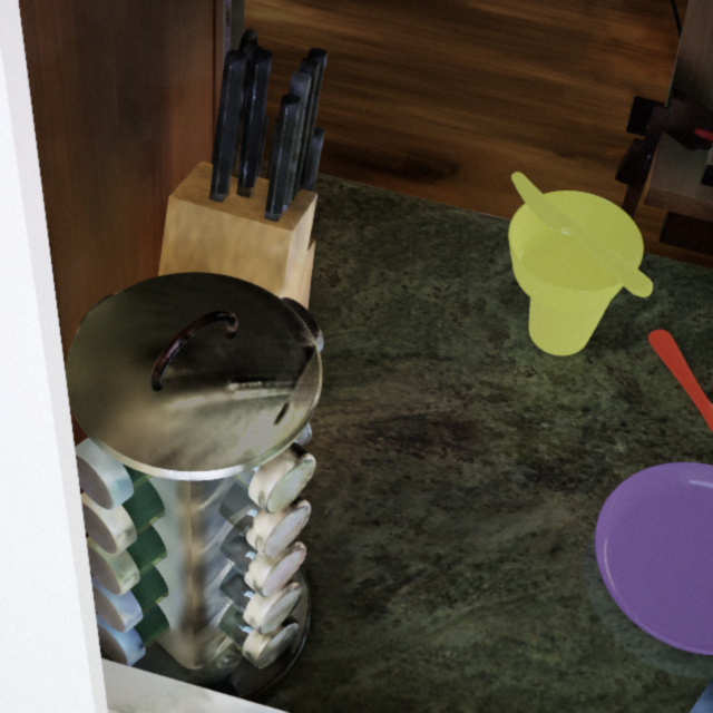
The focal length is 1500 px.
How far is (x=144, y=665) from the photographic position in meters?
1.17

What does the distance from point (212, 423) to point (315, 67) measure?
14.66 inches

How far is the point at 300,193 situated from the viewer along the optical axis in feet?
4.12

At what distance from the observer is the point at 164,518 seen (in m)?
1.01

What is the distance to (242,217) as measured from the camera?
119.2cm

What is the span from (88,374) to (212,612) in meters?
0.25

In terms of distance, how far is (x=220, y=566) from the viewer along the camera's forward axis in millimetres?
1066

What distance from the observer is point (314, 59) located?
1190mm

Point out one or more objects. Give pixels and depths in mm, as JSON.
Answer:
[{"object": "black-handled knife", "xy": [230, 88], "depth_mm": 1150}, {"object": "yellow knife", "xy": [557, 221], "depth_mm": 1331}]

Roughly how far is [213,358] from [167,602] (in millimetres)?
238

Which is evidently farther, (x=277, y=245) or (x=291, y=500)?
(x=277, y=245)

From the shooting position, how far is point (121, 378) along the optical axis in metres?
0.94

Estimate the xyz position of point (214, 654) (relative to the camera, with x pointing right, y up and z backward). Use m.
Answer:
(-0.111, -0.232, -1.167)

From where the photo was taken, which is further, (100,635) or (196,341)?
(100,635)

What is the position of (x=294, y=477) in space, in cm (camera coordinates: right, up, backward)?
(-3.9, -7.7, -95.0)

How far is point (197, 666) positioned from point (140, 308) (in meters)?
0.33

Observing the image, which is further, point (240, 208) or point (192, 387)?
point (240, 208)

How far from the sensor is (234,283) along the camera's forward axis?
3.291ft
